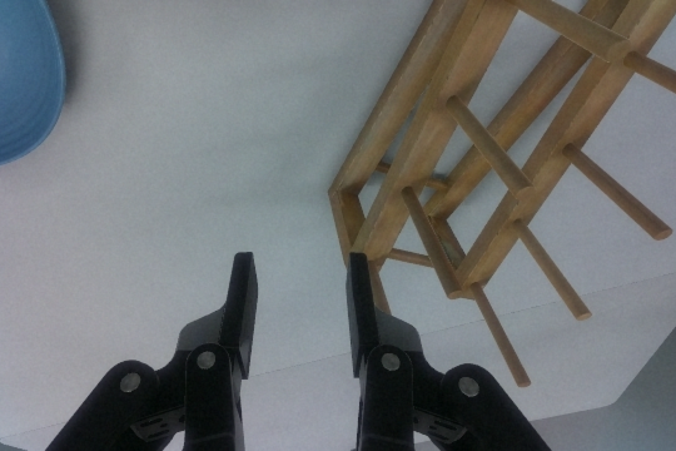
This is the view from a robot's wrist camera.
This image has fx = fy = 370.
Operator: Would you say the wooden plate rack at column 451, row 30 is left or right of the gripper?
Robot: right
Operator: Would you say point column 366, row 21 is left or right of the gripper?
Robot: right
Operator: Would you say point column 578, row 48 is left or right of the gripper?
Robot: right
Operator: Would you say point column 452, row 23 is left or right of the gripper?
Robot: right
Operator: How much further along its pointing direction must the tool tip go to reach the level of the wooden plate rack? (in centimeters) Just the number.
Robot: 16.2
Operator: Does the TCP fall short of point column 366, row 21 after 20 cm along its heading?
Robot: No.
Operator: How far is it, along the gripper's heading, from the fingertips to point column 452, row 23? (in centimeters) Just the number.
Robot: 16.2
